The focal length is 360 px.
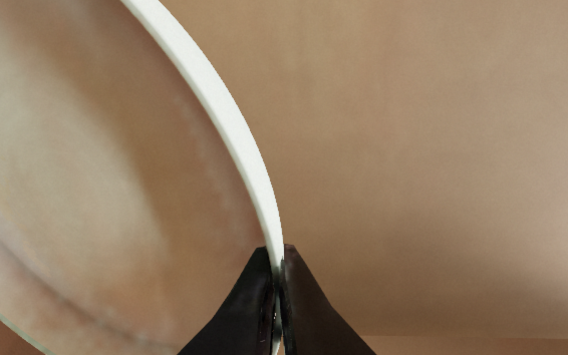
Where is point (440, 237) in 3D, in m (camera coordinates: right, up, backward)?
(0.194, -0.074, -0.460)

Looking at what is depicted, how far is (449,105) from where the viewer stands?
34.8 cm

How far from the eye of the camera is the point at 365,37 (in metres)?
0.31

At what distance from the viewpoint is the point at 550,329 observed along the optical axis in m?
0.60

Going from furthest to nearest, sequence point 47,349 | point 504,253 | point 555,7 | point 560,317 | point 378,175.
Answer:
point 560,317, point 504,253, point 378,175, point 555,7, point 47,349

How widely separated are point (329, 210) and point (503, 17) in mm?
246

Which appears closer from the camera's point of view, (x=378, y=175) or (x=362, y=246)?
(x=378, y=175)

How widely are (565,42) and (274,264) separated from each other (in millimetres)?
360

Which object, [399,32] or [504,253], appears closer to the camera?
[399,32]

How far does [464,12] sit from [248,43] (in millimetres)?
177

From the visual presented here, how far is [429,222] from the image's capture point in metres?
0.44

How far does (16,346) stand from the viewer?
268mm

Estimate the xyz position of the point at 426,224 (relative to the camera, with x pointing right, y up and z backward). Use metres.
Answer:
(0.171, -0.056, -0.445)

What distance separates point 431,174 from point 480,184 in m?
0.06

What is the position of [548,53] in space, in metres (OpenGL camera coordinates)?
(0.228, 0.107, -0.319)

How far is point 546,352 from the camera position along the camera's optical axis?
0.60 metres

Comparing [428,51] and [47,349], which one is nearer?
[47,349]

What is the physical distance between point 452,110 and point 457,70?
4.0cm

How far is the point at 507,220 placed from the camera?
44.3cm

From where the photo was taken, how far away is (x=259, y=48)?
1.019 feet

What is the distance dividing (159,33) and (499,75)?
349mm

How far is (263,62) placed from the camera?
318 millimetres

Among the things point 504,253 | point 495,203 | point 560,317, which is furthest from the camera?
point 560,317
